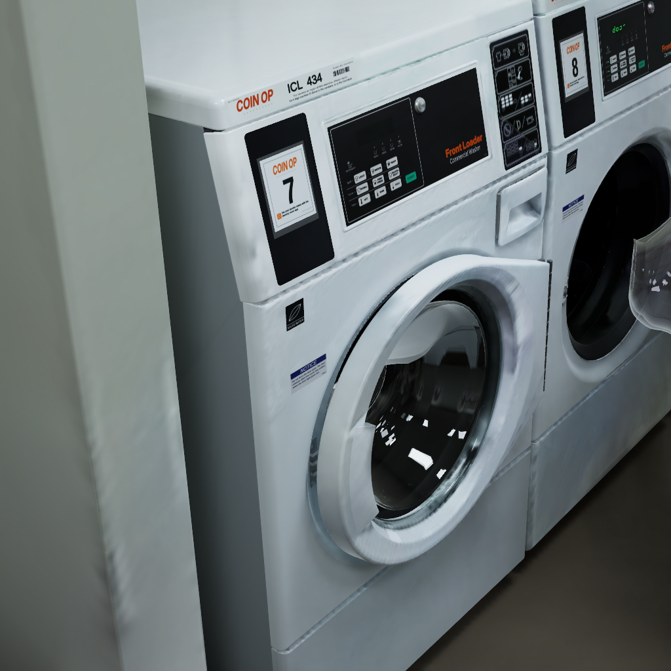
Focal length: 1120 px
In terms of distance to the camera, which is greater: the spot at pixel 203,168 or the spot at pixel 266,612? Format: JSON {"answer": "spot at pixel 266,612"}
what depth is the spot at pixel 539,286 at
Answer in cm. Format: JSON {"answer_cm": 185}
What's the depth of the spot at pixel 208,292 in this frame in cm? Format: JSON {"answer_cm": 142}
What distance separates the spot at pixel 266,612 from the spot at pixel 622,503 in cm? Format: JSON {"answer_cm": 110}
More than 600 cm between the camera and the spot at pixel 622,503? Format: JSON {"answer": false}
